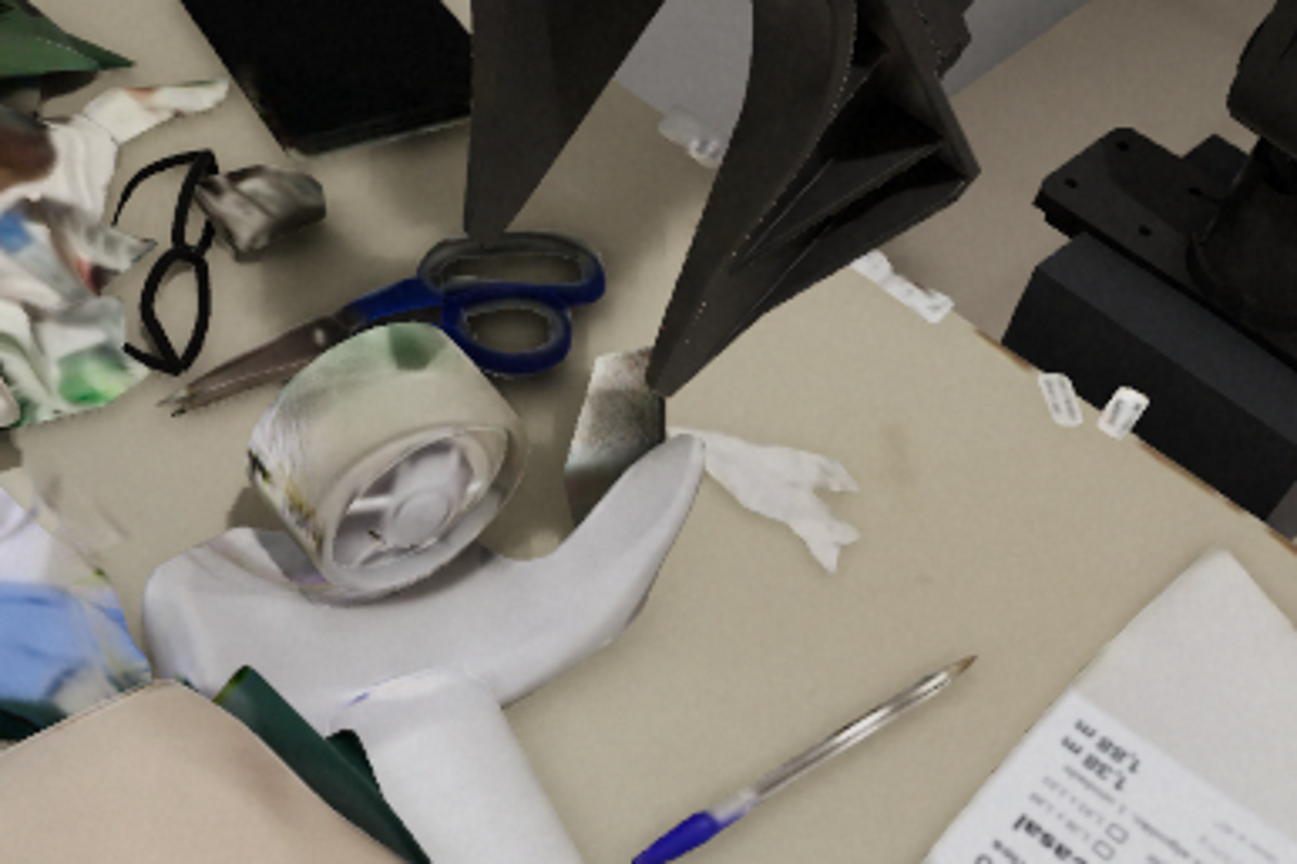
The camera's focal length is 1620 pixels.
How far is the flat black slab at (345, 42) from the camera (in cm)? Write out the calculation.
Actual size ≈ 11.2 cm
Endpoints: (228, 72), (453, 15)
Size in the image = √((453 − 228)² + (72 − 15)²) = 232 px
Depth = focal length × actual size ÷ size in the image = 1620 × 11.2 ÷ 232 = 78.2 cm
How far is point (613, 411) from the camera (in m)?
0.562
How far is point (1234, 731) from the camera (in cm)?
57.6
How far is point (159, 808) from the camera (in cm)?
37.6
